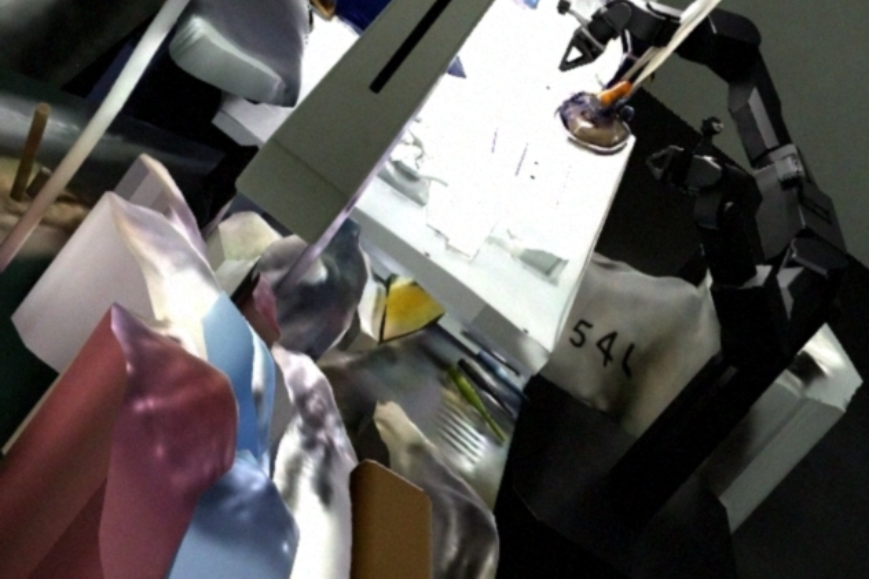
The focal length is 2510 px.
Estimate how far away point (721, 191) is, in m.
4.36
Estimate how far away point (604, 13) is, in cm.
511.5
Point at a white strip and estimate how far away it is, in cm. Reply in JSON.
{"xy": [461, 198], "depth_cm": 449.6}
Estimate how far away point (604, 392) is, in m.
5.74
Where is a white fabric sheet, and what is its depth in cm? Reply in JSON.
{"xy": [550, 175], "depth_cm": 490.4}
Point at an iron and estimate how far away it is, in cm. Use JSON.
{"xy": [587, 131], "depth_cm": 514.6}
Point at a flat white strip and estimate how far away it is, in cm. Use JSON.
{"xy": [477, 228], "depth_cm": 444.3}
